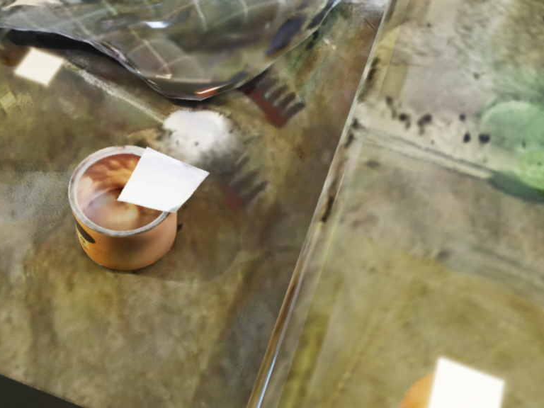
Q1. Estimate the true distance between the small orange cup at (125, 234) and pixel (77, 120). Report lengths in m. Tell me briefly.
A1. approx 0.177 m

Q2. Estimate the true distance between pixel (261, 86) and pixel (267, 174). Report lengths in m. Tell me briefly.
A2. approx 0.107 m

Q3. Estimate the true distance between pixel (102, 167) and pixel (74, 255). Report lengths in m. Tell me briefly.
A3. approx 0.076 m

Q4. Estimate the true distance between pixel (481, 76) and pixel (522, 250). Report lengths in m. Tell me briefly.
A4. approx 0.141 m

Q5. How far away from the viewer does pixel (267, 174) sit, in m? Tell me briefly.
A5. About 0.634 m.

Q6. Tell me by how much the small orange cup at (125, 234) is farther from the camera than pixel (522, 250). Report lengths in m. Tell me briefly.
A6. The small orange cup at (125, 234) is farther by 0.094 m.

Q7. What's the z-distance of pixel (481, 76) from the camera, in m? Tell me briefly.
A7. 0.493 m.

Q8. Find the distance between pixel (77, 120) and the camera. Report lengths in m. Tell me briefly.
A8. That's 0.640 m.

